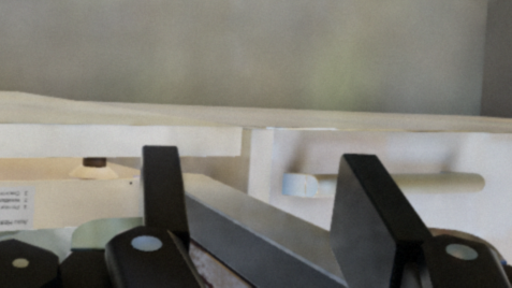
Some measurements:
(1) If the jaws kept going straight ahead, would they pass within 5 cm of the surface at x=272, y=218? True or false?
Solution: False
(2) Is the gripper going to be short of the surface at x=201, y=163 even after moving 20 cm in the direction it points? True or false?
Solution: True
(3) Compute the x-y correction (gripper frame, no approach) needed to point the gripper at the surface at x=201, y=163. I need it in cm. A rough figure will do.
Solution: right: 2; down: 17
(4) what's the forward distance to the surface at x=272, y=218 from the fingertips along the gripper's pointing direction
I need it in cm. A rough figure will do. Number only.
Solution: 18
